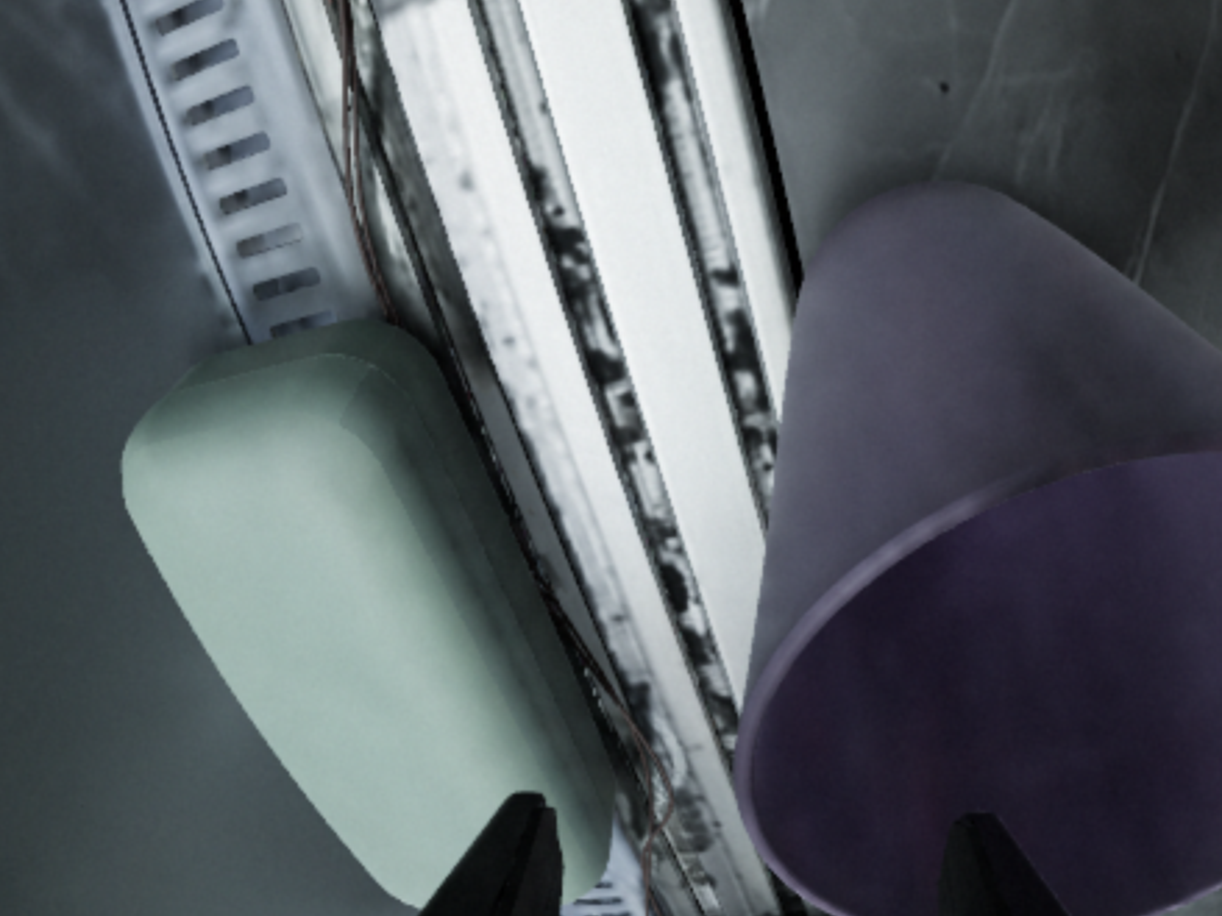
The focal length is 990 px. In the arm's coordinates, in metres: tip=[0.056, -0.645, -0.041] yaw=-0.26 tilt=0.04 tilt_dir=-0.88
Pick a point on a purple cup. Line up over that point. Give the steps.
Purple cup: pixel (1109, 558)
Spot straight below the gripper: (757, 767)
Error right in the image ≈ 0.067 m
Error up in the image ≈ -0.018 m (as if seen from straight overhead; perspective puts the point's pixel above the landing spot)
Image right, in the arm's axes = (cos(yaw), sin(yaw)) = (cos(-0.26), sin(-0.26)) = (0.966, -0.257)
Image up, in the arm's axes = (-sin(yaw), cos(yaw)) = (0.257, 0.966)
Move = error right × image right + error up × image up = 0.067 × (0.966, -0.257) + (-0.018) × (0.257, 0.966) = (0.060, -0.035) m
Target = tip + move = (0.056, -0.645) + (0.060, -0.035) = (0.116, -0.680) m
Distance to move = √(0.060² + (-0.035)²) = 0.069 m
Lined up already (within 0.02 m)? 0.069 ≥ 0.02, so no
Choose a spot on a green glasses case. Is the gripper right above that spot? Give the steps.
Green glasses case: pixel (324, 491)
Spot straight below the gripper: (757, 767)
Error right in the image ≈ -0.080 m
Error up in the image ≈ -0.013 m (as if seen from straight overhead; perspective puts the point's pixel above the landing spot)
Image right, in the arm's axes = (cos(yaw), sin(yaw)) = (cos(-0.26), sin(-0.26)) = (0.966, -0.257)
Image up, in the arm's axes = (-sin(yaw), cos(yaw)) = (0.257, 0.966)
Move = error right × image right + error up × image up = -0.080 × (0.966, -0.257) + (-0.013) × (0.257, 0.966) = (-0.081, 0.008) m
Target = tip + move = (0.056, -0.645) + (-0.081, 0.008) = (-0.025, -0.637) m
Distance to move = √((-0.081)² + 0.008²) = 0.081 m
Lined up (within 0.02 m)? 0.081 ≥ 0.02, so no
